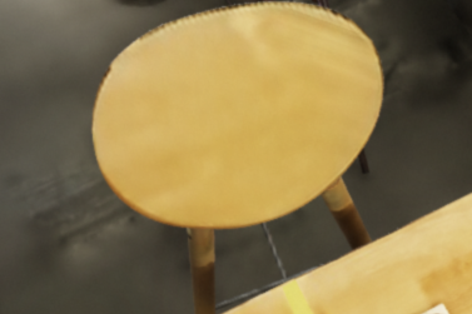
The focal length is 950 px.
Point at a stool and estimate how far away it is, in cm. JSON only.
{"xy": [278, 131], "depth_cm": 135.4}
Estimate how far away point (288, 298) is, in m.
1.301
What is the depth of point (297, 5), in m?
1.411
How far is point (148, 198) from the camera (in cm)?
129.9
